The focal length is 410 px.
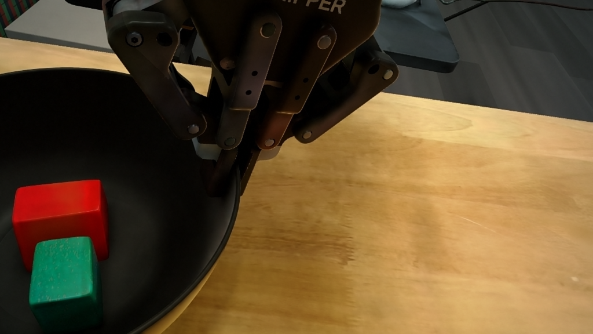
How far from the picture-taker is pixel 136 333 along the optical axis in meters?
0.147

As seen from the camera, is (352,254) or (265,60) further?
(352,254)

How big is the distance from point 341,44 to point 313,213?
17.2cm

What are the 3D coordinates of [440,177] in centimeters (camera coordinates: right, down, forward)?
(13.0, 0.9, 37.4)

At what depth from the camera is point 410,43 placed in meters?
0.629

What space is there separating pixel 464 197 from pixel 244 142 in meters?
0.233

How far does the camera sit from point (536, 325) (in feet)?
0.929

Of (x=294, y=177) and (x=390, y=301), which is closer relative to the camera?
(x=390, y=301)

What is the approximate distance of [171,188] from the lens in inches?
10.29

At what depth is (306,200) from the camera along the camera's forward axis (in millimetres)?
331

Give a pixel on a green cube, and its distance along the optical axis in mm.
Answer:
(69,264), 190 mm

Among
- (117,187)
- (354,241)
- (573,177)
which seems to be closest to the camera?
(117,187)

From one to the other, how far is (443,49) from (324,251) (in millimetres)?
457

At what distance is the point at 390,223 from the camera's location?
12.89 inches

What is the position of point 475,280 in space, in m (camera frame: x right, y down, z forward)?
(0.130, 0.083, 0.301)

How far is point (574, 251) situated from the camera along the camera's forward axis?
1.100ft

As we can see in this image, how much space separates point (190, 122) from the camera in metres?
0.173

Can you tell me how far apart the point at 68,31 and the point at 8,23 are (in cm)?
16.4
